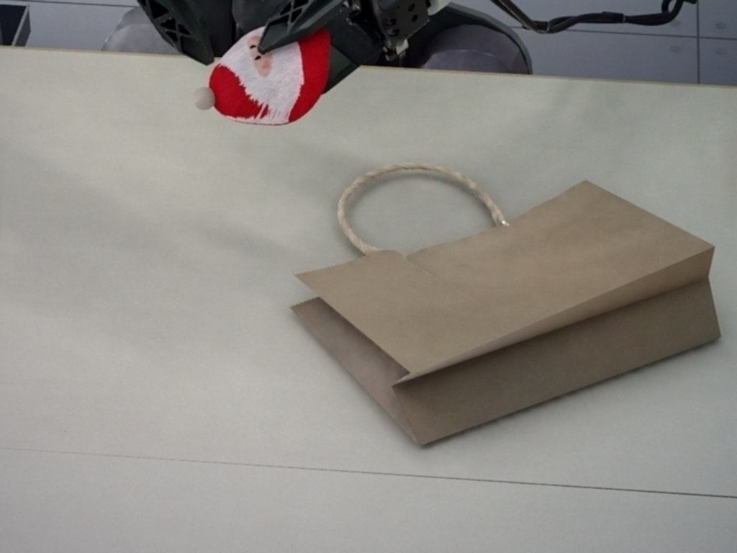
> Tell me the distance between the camera and the brown paper bag at pixel (x=603, y=260). Roughly is fine.
5 feet
> So how far away from us is the spot at (x=434, y=335) in this picture? Roughly is fine.
5 feet
> Distance of the spot at (x=442, y=308) from the lens? Roughly is fine.
5 feet
> From where this photo was taken, how far away is the spot at (x=658, y=380)? Roughly is fine.
5 feet
> Am I right that the spot at (x=550, y=375) is closer to the camera than the spot at (x=692, y=94), or not? True or false?
true
> Report the depth value at the spot at (x=21, y=73). Roughly is fine.
6 feet
> Quick check: how far is the spot at (x=692, y=94) from the spot at (x=469, y=274)? Roughly is fine.
1 foot
> i need the depth for the spot at (x=469, y=274)
Roughly is fine.
5 feet
